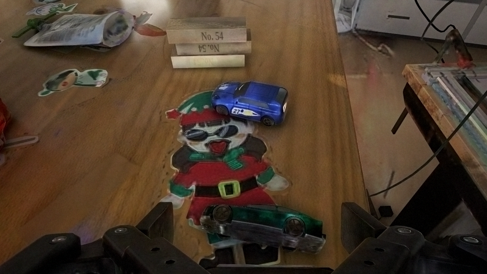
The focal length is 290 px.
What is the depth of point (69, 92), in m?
0.277
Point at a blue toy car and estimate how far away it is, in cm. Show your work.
Pixel: (237, 95)
Endpoints: (213, 91), (287, 109)
Apparent size = √((287 - 213)² + (109 - 91)²) = 76 px
True size ≈ 6.6 cm
Distance = focal length · true size / apparent size = 290 · 6.6 / 76 = 25.2 cm
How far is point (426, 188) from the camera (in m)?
0.707
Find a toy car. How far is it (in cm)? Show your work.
Pixel: (251, 229)
Endpoints: (202, 213), (326, 237)
Apparent size = √((326 - 202)² + (237 - 213)²) = 126 px
True size ≈ 6.9 cm
Distance = focal length · true size / apparent size = 290 · 6.9 / 126 = 15.9 cm
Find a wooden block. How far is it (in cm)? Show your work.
Pixel: (188, 33)
Endpoints: (166, 30), (246, 29)
Apparent size = √((246 - 166)² + (30 - 29)²) = 80 px
True size ≈ 7.5 cm
Distance = focal length · true size / apparent size = 290 · 7.5 / 80 = 27.2 cm
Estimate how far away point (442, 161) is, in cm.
63.3
